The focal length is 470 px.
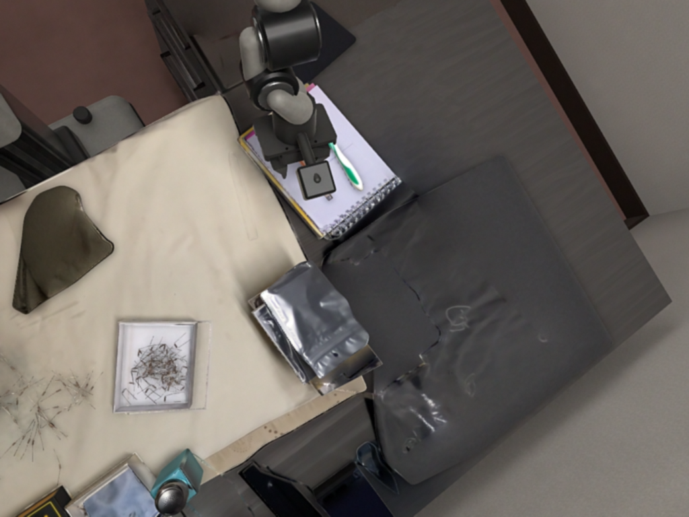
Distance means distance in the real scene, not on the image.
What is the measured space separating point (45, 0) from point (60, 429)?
1.376 meters

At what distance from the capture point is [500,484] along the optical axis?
821mm

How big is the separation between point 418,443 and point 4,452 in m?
0.619

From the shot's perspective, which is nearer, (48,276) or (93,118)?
(48,276)

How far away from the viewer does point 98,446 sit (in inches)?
27.80

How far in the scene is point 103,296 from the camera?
28.55 inches

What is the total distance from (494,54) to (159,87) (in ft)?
3.486

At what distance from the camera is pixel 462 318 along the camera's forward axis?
2.674ft

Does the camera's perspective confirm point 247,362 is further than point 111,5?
No

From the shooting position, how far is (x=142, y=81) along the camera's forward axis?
1.488m

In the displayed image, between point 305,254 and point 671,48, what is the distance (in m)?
1.295

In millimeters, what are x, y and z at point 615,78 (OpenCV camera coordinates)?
(891, -592, 1560)

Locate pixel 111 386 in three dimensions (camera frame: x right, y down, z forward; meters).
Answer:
(-0.352, 0.194, 0.717)

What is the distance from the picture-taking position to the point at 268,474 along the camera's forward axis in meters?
0.733

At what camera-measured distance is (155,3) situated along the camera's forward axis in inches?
41.95

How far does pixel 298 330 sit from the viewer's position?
0.651 m

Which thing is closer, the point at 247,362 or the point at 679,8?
the point at 247,362
